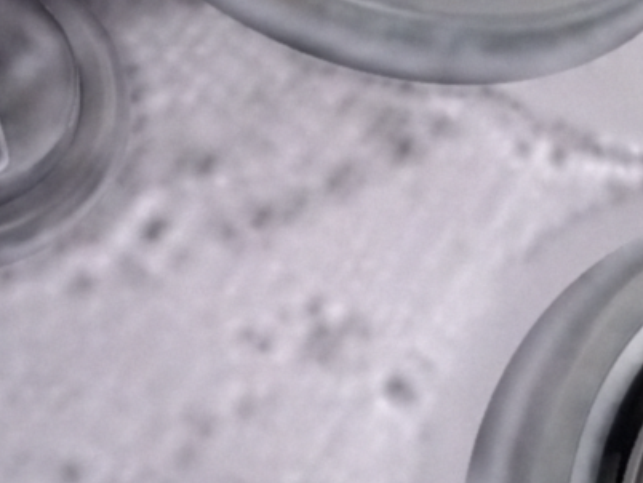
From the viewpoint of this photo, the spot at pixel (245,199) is 18.9 centimeters away.
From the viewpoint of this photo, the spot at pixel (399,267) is 19.1 centimeters away.
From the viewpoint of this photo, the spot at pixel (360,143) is 19.8 centimeters away.
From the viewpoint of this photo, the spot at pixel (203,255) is 18.4 centimeters away.
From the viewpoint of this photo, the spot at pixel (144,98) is 19.2 centimeters away.
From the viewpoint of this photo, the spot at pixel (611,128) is 21.1 centimeters away.
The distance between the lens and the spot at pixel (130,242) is 18.2 centimeters.
